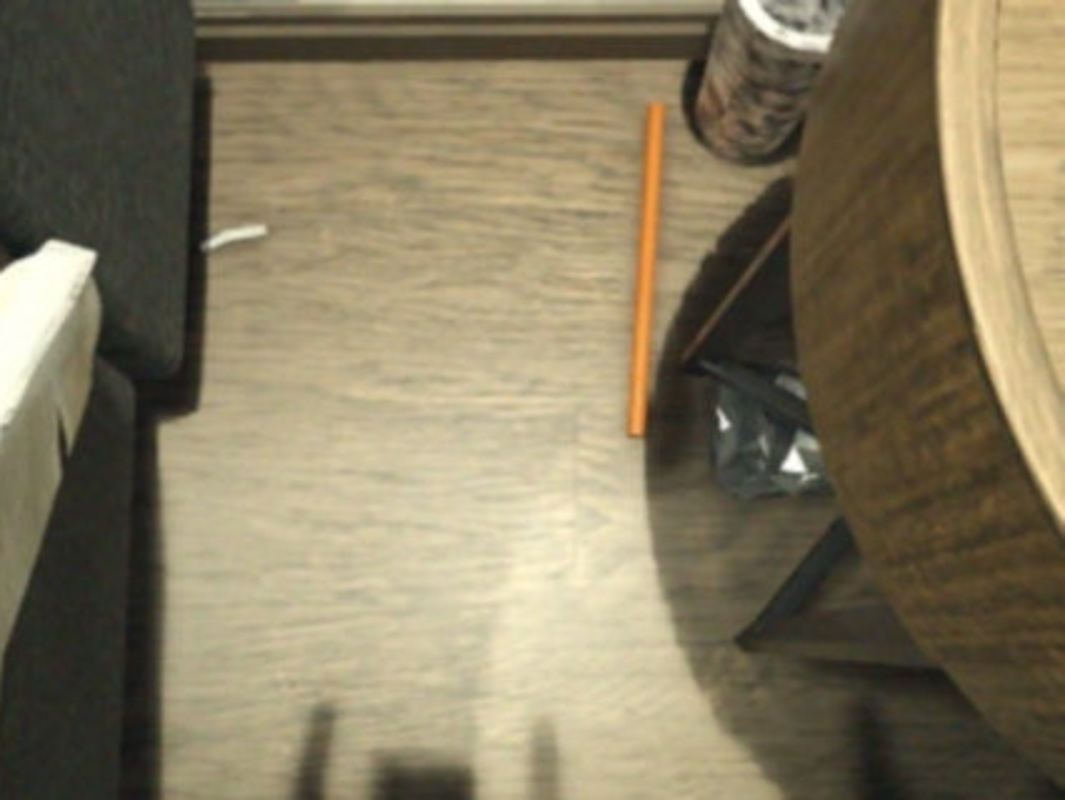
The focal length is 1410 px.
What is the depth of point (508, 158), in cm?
91.4
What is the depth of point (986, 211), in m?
0.315
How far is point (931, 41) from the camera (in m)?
0.327
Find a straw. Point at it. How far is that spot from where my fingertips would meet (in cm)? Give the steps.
Where the fingertips would meet: at (604, 334), depth: about 12.1 cm
Straw: at (653, 111), depth: about 90.6 cm
Forward = object depth - fingertip depth = 90.6 - 12.1 = 78.5 cm
Right of the fingertips: about 13.2 cm
Down from the fingertips: about -18.0 cm
Distance = sqrt(forward^2 + right^2 + down^2) = sqrt(78.5^2 + 13.2^2 + (-18.0)^2) = 81.6 cm
